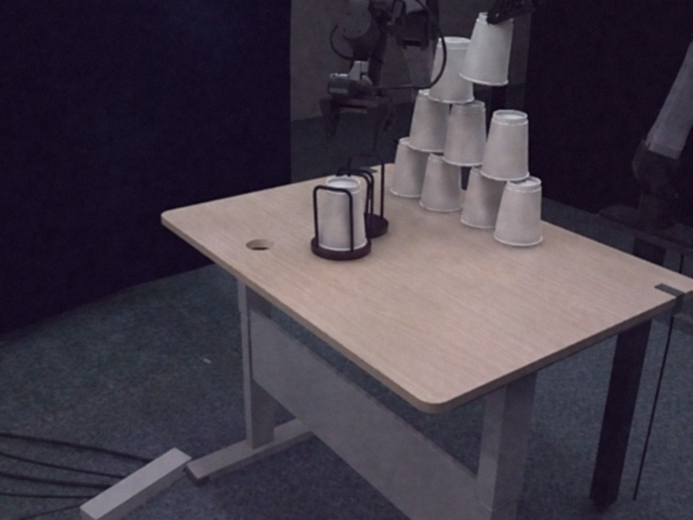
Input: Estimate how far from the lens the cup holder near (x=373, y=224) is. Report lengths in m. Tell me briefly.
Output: 1.42 meters, roughly.
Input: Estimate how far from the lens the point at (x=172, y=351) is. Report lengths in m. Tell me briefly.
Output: 2.28 meters, roughly.
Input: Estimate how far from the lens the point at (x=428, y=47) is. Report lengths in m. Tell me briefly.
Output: 1.62 meters, roughly.
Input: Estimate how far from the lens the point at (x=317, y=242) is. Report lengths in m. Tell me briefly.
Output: 1.35 meters, roughly.
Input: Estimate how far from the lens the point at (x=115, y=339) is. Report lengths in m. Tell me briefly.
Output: 2.34 meters, roughly.
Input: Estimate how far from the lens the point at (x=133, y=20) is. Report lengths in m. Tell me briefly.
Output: 2.34 meters, roughly.
